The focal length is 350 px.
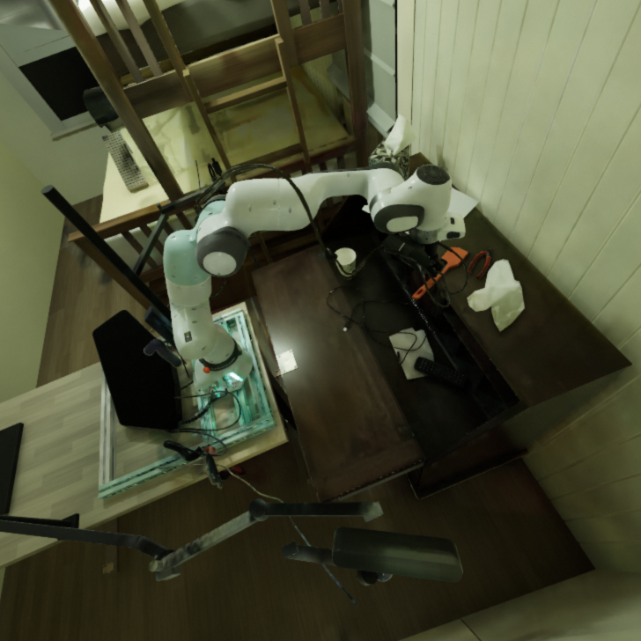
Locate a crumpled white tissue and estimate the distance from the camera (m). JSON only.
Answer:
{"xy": [511, 301], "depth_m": 0.964}

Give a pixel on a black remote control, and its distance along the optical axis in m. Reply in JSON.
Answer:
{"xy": [453, 379], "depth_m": 1.139}

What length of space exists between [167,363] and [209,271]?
0.724 meters

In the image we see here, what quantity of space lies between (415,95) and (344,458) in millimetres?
1316

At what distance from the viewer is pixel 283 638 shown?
5.144 ft

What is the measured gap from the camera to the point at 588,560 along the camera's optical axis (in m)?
1.523

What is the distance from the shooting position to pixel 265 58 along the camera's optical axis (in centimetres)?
135.2

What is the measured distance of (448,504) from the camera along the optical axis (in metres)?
1.699

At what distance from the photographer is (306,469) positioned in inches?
74.10

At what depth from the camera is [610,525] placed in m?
1.275

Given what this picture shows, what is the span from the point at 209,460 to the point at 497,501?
1.335 meters

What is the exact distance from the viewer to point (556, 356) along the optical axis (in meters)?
0.890

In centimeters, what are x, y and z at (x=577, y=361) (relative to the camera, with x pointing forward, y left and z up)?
(87.5, -61.7, -9.4)

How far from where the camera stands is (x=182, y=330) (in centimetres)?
93.3

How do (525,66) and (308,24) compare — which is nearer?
(525,66)

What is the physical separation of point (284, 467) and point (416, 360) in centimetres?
108.1

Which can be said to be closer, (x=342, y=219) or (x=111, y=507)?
(x=111, y=507)

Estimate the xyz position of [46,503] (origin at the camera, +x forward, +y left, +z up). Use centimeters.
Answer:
(120.8, 92.4, -60.5)
